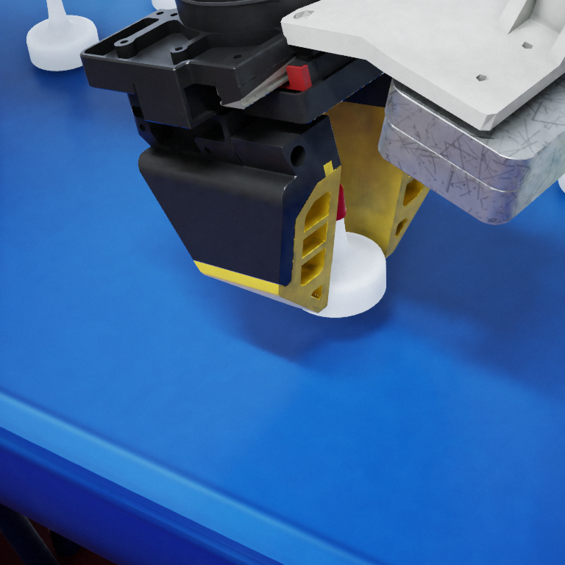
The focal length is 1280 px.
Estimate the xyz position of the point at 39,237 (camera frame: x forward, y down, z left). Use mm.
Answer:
(483, -17, 92)

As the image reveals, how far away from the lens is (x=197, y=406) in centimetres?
40.7

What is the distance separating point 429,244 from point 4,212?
0.165 m

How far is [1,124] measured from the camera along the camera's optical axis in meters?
0.547

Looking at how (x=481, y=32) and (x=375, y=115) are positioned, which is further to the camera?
(x=375, y=115)

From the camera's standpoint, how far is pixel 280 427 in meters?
0.397

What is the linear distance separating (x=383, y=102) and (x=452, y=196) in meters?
0.076

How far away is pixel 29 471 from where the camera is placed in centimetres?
40.5

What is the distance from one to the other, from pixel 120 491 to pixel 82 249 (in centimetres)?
12.1

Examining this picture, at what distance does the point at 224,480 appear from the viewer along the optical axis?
1.255ft

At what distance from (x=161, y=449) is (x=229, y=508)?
3.3cm

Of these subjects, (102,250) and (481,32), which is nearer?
(481,32)

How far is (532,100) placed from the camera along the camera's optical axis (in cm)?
31.8

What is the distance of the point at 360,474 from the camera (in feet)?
1.246

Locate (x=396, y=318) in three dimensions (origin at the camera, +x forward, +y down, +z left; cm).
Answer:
(43.2, 1.2, -3.9)

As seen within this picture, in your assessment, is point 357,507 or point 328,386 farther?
point 328,386

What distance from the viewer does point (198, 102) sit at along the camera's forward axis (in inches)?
13.63
